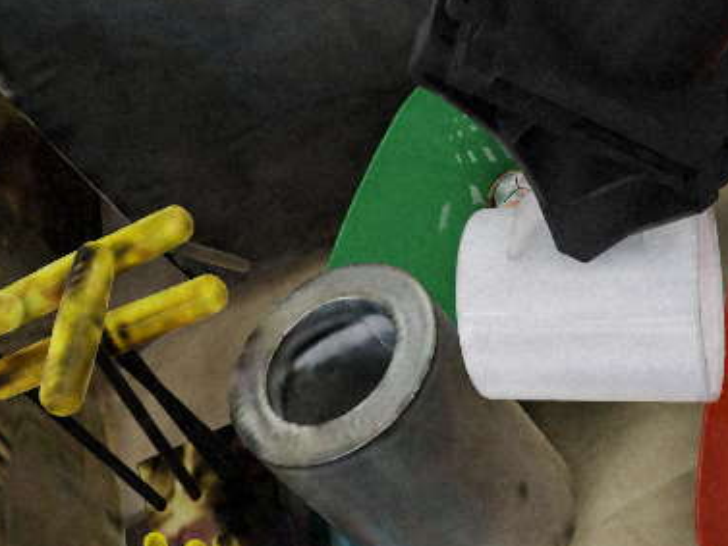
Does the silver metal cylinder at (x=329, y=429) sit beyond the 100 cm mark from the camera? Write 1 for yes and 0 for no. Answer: 0
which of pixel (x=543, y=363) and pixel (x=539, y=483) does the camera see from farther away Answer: Pixel (x=539, y=483)
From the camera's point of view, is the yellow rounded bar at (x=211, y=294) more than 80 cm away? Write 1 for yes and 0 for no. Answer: 0
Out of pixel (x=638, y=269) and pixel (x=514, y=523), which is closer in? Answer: Pixel (x=638, y=269)
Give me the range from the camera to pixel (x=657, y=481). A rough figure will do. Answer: 65 cm
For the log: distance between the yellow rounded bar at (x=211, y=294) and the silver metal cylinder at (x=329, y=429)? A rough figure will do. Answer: 9 cm
